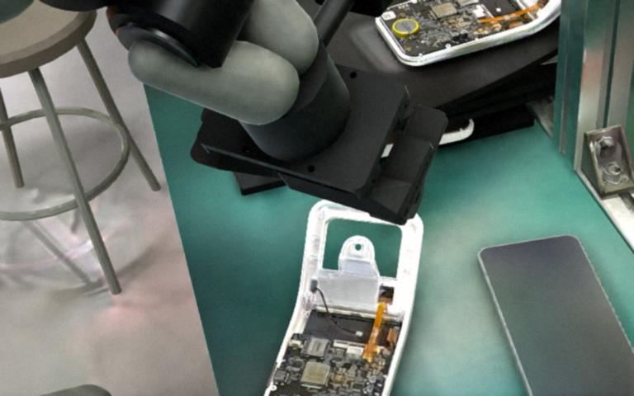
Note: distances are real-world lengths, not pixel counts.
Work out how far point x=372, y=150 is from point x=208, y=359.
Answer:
1.16 m.
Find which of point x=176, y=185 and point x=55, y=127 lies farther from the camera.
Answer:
Point x=55, y=127.
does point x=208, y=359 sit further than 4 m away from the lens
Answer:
No.
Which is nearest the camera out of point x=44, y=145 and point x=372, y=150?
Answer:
Point x=372, y=150.
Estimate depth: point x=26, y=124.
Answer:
2.19 m.
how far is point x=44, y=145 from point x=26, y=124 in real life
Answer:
0.09 m.
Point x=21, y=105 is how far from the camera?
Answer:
2.25 m.
